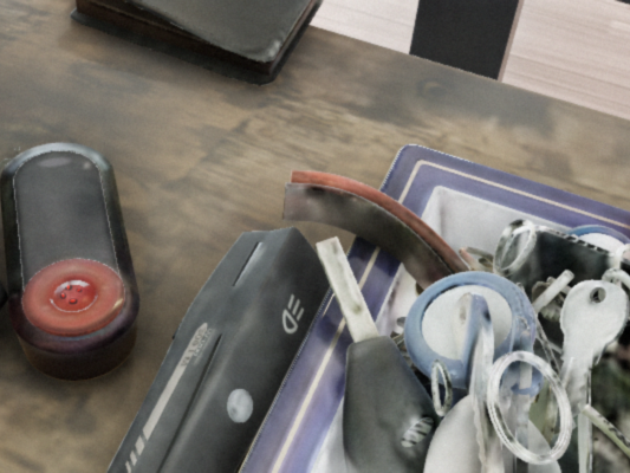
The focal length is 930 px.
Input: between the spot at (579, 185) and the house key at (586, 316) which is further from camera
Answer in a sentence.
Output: That would be the spot at (579, 185).
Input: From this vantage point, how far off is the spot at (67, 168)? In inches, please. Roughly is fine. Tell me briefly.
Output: Approximately 13 in.
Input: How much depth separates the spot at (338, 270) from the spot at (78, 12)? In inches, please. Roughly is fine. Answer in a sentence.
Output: My estimate is 6 in.
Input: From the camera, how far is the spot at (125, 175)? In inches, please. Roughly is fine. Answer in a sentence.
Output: It's about 14 in away.
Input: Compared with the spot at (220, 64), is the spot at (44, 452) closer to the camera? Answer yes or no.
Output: yes
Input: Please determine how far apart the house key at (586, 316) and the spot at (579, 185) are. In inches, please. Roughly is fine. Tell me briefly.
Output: approx 5 in
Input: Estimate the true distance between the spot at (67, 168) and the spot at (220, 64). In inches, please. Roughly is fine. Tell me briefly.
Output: About 4 in apart.
